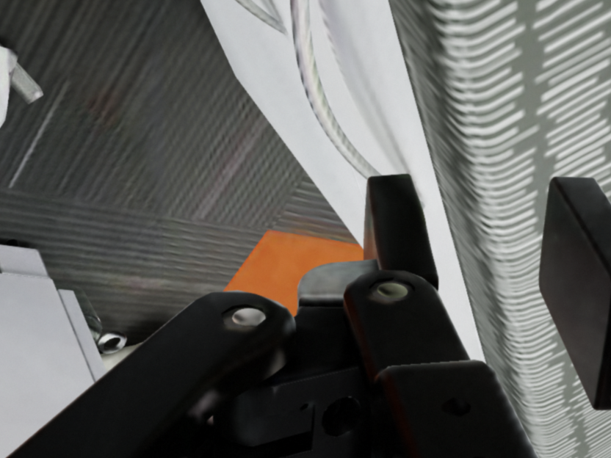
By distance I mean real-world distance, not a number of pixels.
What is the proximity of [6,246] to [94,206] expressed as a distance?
0.106 metres

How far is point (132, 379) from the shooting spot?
0.109 metres

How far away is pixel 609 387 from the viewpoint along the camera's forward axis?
14.2cm

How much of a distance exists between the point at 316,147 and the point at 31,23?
0.342 metres

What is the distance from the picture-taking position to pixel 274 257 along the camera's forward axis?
1352 millimetres

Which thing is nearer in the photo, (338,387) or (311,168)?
(338,387)

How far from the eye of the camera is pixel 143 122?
1076mm

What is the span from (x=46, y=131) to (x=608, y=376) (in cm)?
94.3

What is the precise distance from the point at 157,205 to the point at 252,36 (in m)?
0.482

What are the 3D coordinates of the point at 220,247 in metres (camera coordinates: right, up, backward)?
(-0.108, -0.024, -1.286)

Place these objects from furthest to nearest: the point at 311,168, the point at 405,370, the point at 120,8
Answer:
the point at 120,8
the point at 311,168
the point at 405,370

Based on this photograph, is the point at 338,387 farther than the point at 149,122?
No

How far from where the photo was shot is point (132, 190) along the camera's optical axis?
44.92 inches

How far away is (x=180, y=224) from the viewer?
1.219 m

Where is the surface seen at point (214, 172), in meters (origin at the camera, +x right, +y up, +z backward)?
(-0.106, 0.066, -1.181)

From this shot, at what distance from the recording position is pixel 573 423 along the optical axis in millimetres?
591

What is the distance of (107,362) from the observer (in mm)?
1287

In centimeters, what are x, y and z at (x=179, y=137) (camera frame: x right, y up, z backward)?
(-13.9, 10.1, -111.5)

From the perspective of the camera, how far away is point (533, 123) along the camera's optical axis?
0.363 meters

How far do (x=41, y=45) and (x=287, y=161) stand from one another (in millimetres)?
367

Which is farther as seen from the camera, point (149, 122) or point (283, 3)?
point (149, 122)

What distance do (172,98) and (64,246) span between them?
225 mm

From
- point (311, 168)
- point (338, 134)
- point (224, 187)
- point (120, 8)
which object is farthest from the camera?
point (224, 187)
